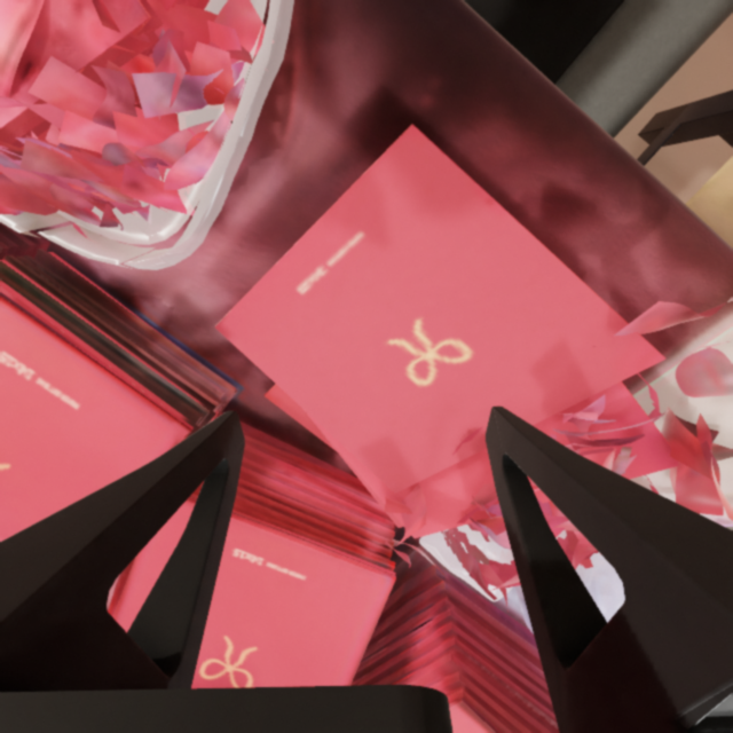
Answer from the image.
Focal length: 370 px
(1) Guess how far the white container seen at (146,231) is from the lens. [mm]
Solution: Roughly 214 mm.
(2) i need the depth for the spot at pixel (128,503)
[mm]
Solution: Roughly 66 mm.
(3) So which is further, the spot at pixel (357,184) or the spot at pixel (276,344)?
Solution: The spot at pixel (276,344).
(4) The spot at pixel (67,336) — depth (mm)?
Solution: Roughly 202 mm.
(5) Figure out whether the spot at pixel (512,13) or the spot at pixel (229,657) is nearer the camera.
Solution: The spot at pixel (229,657).
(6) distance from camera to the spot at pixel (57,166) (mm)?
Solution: Roughly 169 mm.
